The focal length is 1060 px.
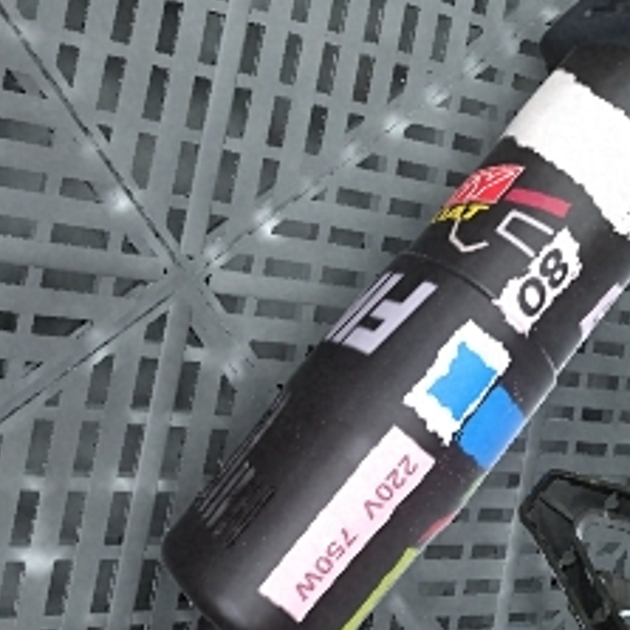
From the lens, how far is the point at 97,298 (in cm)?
31.8

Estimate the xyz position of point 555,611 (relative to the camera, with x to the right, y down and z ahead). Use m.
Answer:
(0.094, 0.114, 0.417)

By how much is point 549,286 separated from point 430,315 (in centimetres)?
3.7

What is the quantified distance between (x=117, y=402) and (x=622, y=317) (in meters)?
0.199

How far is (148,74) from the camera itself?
1.022 feet

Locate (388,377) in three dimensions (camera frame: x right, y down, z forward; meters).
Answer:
(0.021, 0.017, 0.298)

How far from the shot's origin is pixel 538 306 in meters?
0.305

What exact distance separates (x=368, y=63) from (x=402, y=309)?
92 mm

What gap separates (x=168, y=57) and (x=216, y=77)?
0.015 meters

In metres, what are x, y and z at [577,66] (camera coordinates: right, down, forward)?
(0.084, -0.080, 0.327)

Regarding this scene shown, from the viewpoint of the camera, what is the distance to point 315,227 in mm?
347

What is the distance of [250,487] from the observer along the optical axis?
0.302 m

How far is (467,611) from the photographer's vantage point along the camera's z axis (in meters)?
0.396

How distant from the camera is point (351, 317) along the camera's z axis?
1.051 feet

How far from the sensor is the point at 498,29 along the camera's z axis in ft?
1.177

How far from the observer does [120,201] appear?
315mm
